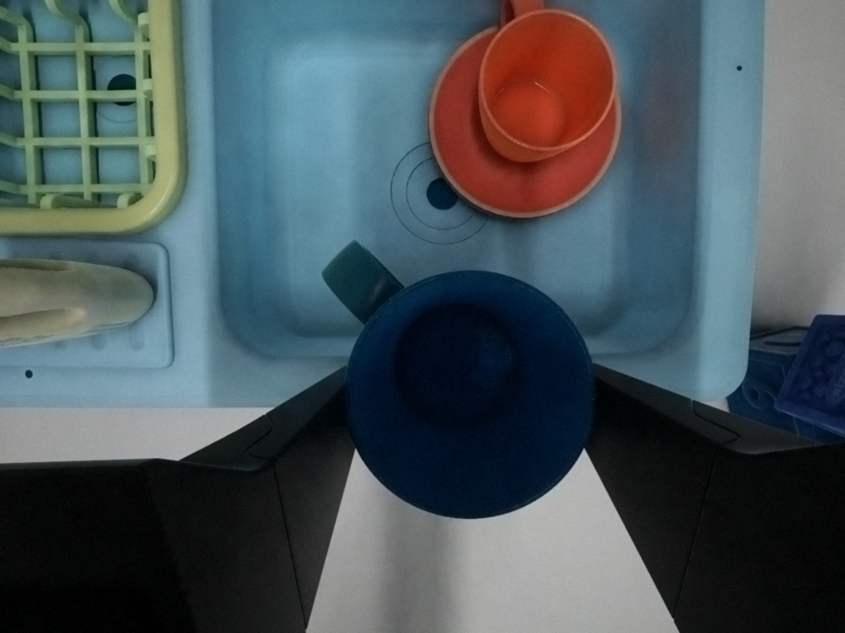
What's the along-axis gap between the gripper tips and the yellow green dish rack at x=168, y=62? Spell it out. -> eight centimetres
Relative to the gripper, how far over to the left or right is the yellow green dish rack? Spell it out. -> left eleven centimetres
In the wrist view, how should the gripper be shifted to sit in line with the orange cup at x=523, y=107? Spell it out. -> right four centimetres, up nine centimetres
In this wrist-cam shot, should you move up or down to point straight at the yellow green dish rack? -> up
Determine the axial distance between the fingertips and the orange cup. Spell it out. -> thirteen centimetres
